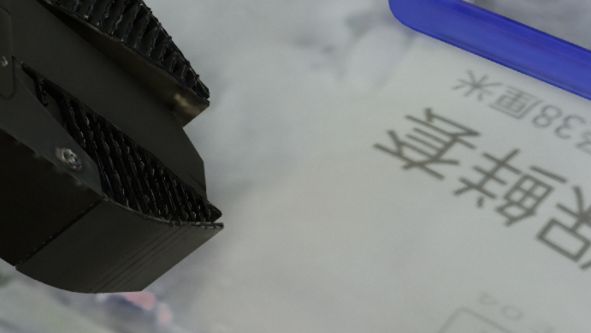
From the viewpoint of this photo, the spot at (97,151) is 80.2 centimeters away.
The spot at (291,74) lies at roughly 88.7 centimeters from the camera.
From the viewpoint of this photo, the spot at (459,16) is 89.5 centimeters away.
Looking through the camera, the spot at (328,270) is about 84.2 centimeters away.
